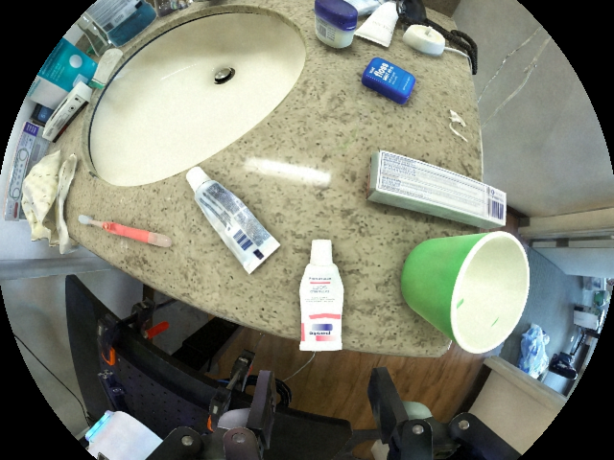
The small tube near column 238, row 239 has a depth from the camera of 171 millimeters.
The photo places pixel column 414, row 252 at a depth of 160 millimeters.
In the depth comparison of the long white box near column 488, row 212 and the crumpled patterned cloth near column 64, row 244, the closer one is the long white box.
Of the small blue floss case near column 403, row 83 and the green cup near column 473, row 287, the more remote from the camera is the small blue floss case.
